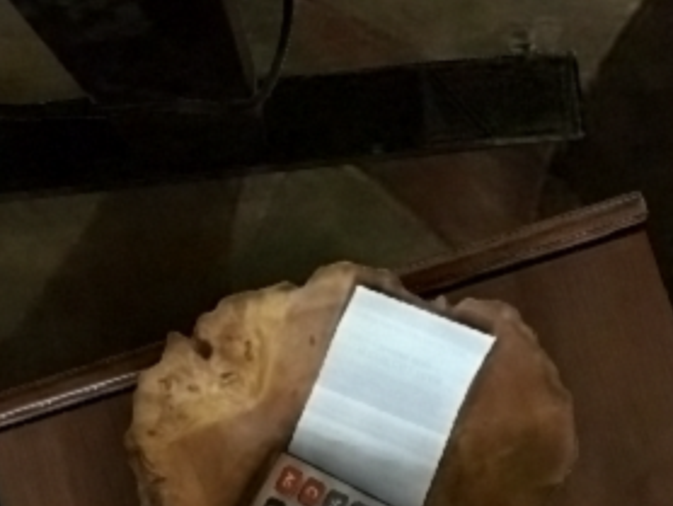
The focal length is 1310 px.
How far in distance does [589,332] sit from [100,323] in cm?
54.0

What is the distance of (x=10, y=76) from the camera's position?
1177mm

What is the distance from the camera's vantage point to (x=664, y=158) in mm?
1158

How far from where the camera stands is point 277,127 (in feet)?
3.413

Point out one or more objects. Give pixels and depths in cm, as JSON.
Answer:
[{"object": "wooden dish", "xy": [269, 335], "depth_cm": 70.1}]

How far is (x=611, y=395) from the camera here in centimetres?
73.4

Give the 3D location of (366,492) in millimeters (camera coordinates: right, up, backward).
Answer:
(16, -130, -703)

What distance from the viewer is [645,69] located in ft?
3.833

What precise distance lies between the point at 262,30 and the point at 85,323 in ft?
0.999

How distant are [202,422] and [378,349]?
104 millimetres

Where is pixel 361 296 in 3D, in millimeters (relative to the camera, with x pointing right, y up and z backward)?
(13, -23, -690)

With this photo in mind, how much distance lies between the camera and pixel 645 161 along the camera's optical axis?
1.158m

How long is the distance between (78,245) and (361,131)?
0.949 feet

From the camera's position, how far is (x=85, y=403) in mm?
758

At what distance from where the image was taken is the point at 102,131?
41.00 inches
